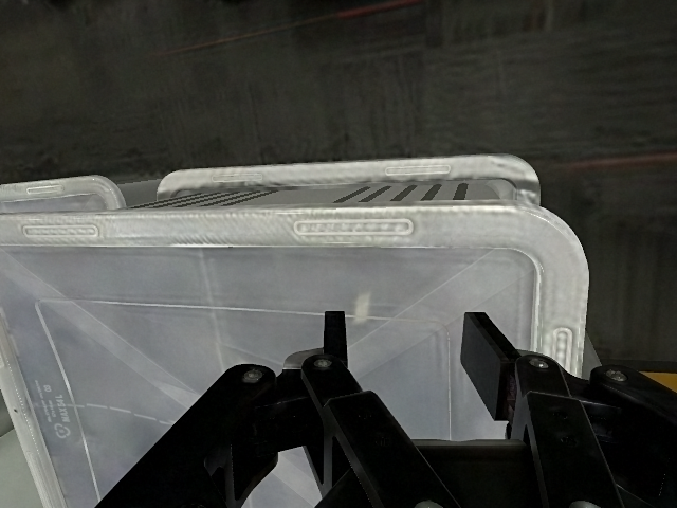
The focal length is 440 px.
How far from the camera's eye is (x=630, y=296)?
856 mm

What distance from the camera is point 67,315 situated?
1.454 feet

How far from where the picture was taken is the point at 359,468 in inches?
3.25

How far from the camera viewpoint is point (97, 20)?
3.331 feet

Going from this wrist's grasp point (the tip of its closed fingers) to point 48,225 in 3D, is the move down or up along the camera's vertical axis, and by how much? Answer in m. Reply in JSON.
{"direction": "up", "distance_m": 0.056}

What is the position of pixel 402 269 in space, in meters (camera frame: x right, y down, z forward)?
(0.046, 0.011, 0.320)

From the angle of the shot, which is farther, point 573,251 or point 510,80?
point 510,80

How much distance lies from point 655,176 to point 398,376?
711 millimetres

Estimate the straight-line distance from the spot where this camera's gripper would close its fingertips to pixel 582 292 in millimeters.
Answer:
170

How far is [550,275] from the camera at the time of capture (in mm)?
284

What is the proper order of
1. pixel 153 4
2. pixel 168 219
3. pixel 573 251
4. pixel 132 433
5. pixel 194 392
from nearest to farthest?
pixel 573 251 → pixel 168 219 → pixel 194 392 → pixel 132 433 → pixel 153 4

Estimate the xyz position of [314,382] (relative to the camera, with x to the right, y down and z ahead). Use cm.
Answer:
(-0.6, 3.3, 11.3)

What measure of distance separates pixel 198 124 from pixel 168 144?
0.10 meters

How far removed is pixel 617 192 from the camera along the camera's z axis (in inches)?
31.88

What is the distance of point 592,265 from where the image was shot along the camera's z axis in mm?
859

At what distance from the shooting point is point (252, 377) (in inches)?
4.54

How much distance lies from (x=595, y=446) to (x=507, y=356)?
0.159 feet

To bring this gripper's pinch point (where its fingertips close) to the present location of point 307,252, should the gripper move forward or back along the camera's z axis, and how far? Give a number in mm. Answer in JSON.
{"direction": "forward", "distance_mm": 167}

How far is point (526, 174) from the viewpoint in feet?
1.83

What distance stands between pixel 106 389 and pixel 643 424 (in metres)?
0.49

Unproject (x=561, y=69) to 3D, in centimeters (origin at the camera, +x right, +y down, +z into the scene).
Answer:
(39.0, -32.3, 77.9)

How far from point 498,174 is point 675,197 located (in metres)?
0.45

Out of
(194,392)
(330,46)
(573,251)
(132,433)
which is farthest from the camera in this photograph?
(330,46)

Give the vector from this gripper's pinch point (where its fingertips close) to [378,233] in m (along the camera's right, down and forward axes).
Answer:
(0.003, -0.045, 0.136)

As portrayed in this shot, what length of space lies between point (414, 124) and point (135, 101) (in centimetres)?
65.8

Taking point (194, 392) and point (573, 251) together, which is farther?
point (194, 392)
